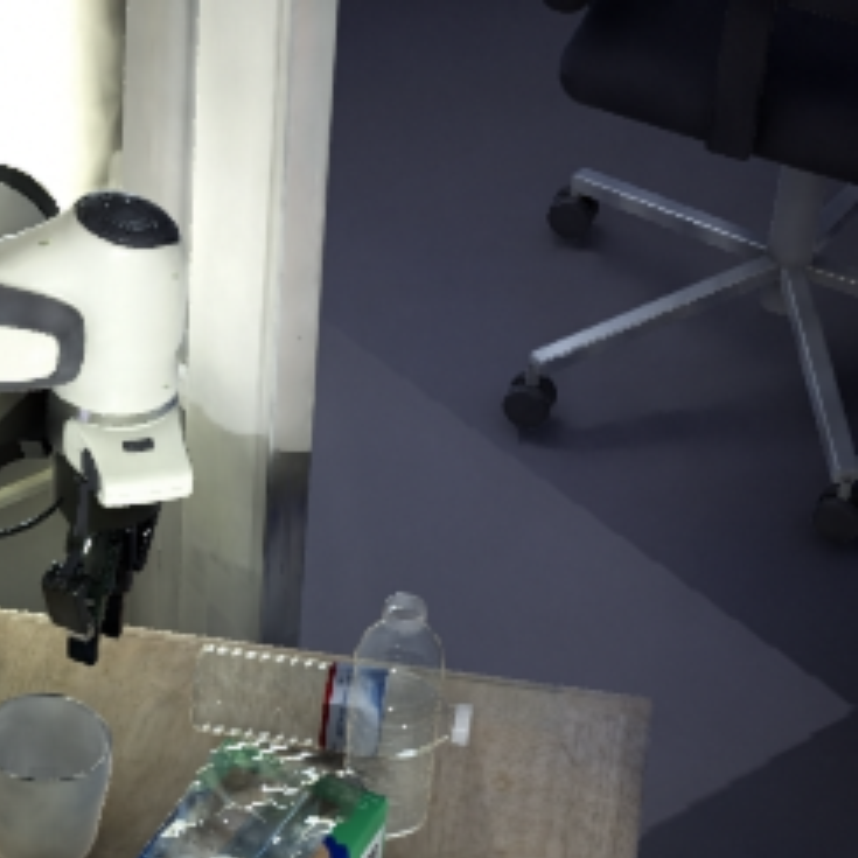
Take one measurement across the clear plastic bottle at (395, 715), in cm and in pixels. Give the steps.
Real size ≈ 6.1 cm
Edge pixels: (350, 711), (437, 720)
Size in pixels = √((437 − 350)² + (720 − 711)²) = 87 px
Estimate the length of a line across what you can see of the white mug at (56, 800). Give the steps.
Real size ≈ 12.2 cm
Edge pixels: (9, 700), (83, 857)
Size in pixels = √((83 − 9)² + (857 − 700)²) = 174 px
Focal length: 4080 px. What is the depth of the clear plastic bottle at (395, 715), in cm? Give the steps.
Distance from the camera = focal length × real size / size in pixels = 4080 × 6.1 / 87 = 286.1 cm
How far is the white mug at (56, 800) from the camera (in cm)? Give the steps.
Distance from the camera = focal length × real size / size in pixels = 4080 × 12.2 / 174 = 286.1 cm
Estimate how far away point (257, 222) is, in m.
3.12
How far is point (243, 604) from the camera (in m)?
3.37
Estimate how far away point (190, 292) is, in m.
3.24
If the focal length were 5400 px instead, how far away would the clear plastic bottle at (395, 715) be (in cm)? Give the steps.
Distance from the camera = focal length × real size / size in pixels = 5400 × 6.1 / 87 = 378.6 cm
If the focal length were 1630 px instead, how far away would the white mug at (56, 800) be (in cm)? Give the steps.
Distance from the camera = focal length × real size / size in pixels = 1630 × 12.2 / 174 = 114.3 cm
